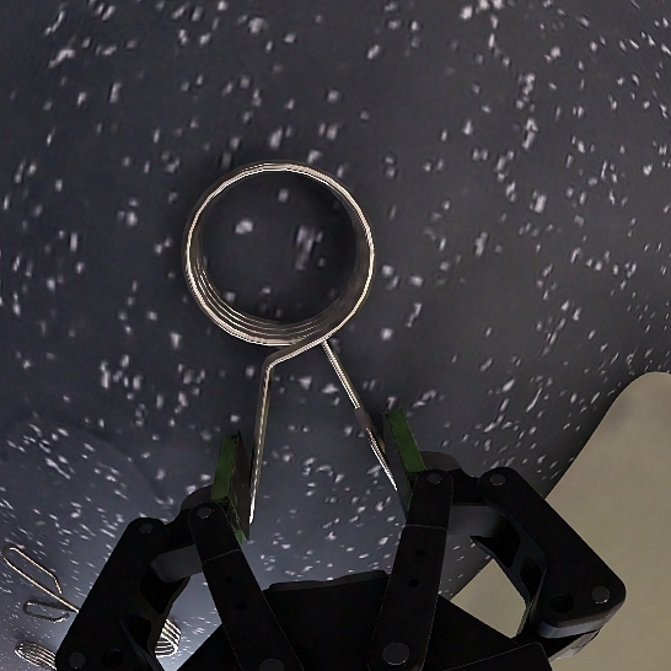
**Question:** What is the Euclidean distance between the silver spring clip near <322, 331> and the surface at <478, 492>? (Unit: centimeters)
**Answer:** Roughly 6.8 centimeters.

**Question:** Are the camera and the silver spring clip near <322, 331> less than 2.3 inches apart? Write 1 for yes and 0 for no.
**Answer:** 0

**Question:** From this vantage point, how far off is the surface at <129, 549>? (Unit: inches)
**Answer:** Close to 3.7 inches.

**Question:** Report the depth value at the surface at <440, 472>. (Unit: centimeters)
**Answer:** It's about 11.6 centimeters away.

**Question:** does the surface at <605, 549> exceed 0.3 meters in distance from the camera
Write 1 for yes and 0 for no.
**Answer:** 0

